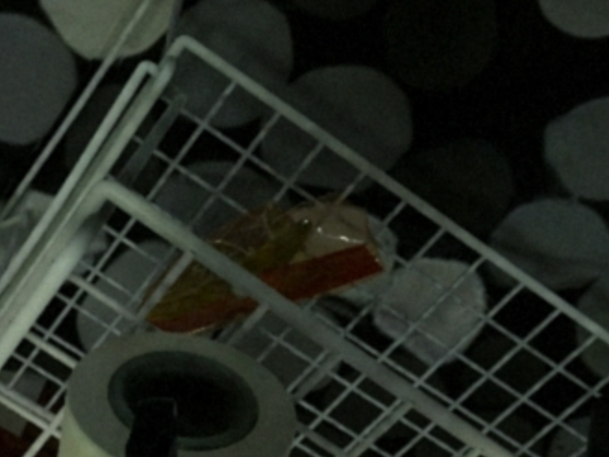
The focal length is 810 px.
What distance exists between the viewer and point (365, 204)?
58.6cm

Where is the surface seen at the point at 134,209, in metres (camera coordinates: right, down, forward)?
(-0.048, -0.005, 0.225)

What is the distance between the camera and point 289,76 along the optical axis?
54.0cm

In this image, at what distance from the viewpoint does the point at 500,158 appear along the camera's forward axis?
588 millimetres

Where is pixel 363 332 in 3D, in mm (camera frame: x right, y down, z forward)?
(44, 80, 628)

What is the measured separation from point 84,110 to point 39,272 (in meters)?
0.382

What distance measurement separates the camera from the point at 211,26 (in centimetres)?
54.7

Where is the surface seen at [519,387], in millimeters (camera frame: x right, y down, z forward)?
(169, 127, 660)

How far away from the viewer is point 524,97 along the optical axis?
563mm

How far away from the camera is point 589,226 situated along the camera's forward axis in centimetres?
59.9

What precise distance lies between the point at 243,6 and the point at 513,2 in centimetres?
17.5

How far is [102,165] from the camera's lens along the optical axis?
1.300 ft

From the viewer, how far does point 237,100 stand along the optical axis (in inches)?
21.36

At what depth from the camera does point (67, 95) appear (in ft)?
1.921
